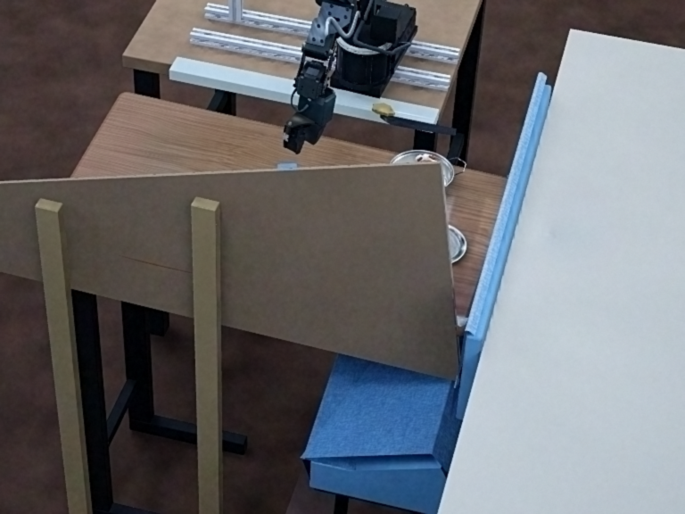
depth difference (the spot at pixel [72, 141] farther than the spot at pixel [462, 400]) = 1.45 metres
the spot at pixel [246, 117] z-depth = 3.74 metres
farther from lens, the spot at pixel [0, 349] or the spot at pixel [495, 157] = the spot at pixel [495, 157]
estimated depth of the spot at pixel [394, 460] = 2.34 metres
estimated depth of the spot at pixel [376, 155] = 2.58 metres
